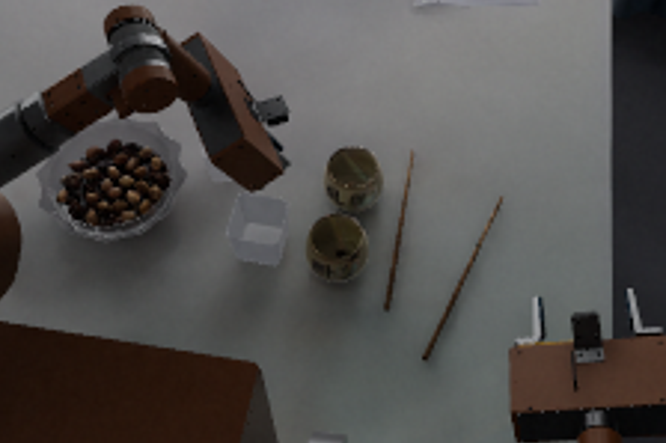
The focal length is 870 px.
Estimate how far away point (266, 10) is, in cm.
131.1
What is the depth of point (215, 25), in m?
1.292
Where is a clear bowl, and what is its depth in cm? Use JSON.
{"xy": [111, 132], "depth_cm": 113.1}
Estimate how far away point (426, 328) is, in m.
1.031
